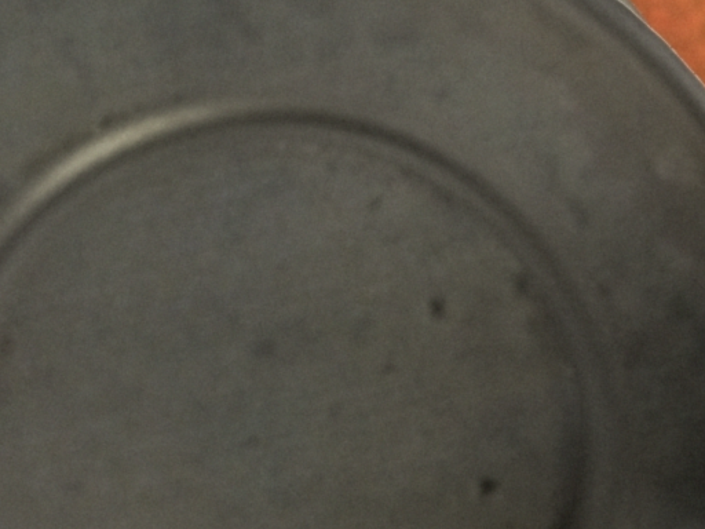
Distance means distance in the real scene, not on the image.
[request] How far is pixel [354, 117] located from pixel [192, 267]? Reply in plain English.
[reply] 0.02 m or so.
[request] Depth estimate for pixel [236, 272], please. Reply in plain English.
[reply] It's roughly 0.09 m from the lens.
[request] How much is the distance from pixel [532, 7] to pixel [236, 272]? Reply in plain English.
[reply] Approximately 0.03 m.
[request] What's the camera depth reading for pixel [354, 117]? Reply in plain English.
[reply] 0.08 m.
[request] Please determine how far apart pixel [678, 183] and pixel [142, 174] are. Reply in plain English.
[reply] 0.05 m or so.
